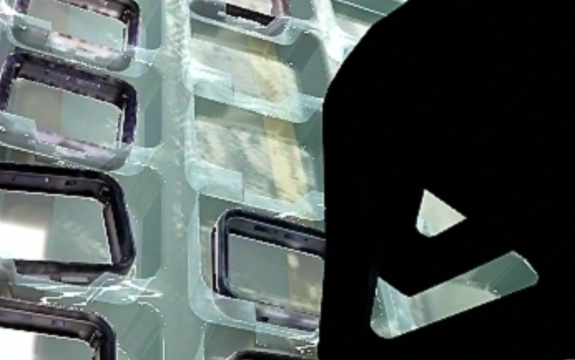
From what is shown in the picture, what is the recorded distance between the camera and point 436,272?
21.6 cm

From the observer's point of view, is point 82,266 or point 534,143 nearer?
point 534,143

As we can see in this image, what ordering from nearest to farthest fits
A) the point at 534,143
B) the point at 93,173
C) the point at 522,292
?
1. the point at 534,143
2. the point at 522,292
3. the point at 93,173

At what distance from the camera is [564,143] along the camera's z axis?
142mm

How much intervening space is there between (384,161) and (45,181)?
0.164 meters

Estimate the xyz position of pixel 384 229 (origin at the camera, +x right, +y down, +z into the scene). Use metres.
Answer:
(0.019, 0.010, 0.171)

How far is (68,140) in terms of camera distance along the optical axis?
287 millimetres

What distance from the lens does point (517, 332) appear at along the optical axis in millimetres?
156

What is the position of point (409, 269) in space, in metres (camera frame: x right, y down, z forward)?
(0.030, 0.022, 0.219)

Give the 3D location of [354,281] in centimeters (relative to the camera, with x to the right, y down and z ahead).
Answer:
(1.3, 2.0, 17.3)

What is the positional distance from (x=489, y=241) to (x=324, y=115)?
79 millimetres

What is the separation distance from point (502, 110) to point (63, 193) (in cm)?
17.8

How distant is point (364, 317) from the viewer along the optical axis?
7.08 inches

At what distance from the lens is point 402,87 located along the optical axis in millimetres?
135

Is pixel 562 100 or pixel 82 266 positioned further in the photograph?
pixel 82 266

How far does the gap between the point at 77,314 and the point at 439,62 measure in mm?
144

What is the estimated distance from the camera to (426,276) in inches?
8.58

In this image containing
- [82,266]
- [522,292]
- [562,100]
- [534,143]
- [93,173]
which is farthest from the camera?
[93,173]

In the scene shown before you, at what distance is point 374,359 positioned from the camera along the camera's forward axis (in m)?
0.184

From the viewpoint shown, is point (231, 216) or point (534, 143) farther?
point (231, 216)

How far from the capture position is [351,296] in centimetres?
17.7
